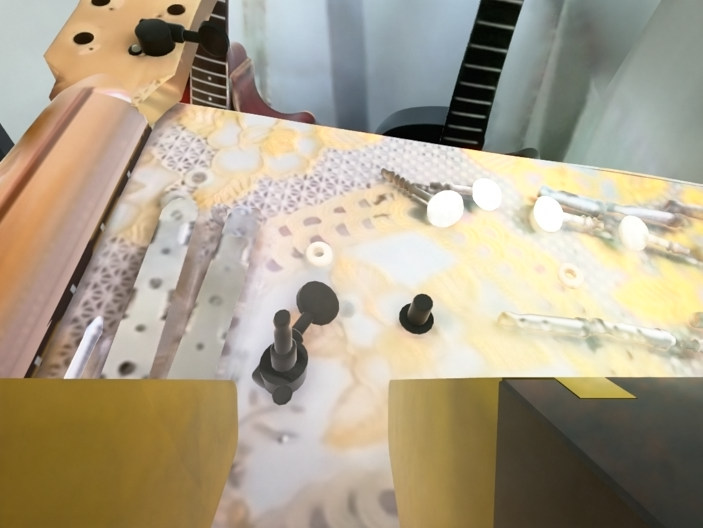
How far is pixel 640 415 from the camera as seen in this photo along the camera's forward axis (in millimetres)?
24

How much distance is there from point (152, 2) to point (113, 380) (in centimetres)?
27.3

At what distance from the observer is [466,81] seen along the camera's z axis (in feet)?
1.82

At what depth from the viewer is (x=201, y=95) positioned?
61.1 cm

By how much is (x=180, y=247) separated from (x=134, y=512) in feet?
0.44

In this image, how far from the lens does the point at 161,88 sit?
21.8cm

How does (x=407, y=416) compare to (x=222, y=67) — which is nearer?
(x=407, y=416)

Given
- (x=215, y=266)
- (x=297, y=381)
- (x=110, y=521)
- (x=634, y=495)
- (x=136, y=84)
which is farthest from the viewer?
(x=136, y=84)

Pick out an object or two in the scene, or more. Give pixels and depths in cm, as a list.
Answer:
- white button tuning peg [451,206]: 20.0 cm
- black handled screwdriver [77,362]: 14.0 cm
- perforated silver plate [127,351]: 14.5 cm
- long silver rod [563,323]: 17.1 cm

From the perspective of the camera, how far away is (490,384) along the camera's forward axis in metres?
0.03

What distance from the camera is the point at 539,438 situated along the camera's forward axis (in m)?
0.02

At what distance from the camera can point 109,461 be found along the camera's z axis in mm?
45

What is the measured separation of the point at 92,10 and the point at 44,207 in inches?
5.71

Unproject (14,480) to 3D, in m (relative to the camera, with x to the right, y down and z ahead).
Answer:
(-0.026, 0.017, 0.033)

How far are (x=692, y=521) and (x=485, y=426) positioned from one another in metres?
0.02

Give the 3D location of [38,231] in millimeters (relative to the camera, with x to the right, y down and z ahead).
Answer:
(-114, -12, 156)

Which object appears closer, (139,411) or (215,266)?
(139,411)

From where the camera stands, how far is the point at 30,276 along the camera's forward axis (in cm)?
14.8
